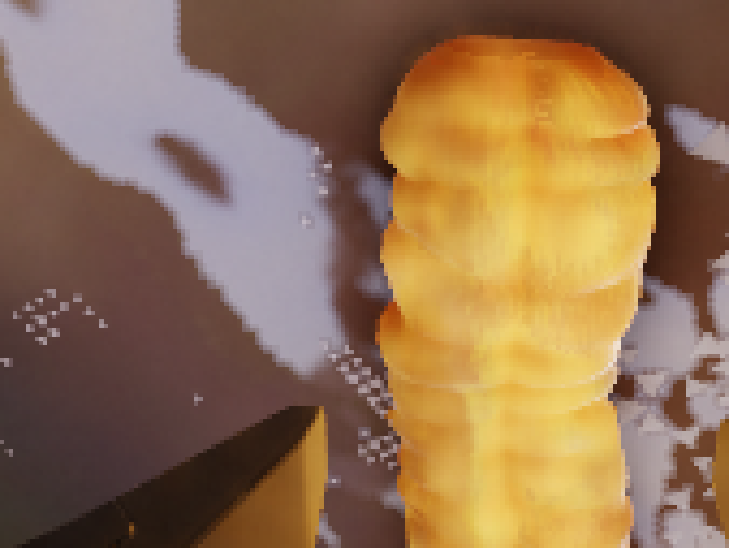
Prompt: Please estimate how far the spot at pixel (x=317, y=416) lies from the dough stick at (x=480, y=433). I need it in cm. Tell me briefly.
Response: ~5.7 centimeters

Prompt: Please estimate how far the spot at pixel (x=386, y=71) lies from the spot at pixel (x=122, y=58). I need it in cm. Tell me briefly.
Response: ~3.9 centimeters

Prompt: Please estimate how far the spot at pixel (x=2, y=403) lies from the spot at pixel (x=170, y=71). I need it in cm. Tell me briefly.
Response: ~7.5 centimeters

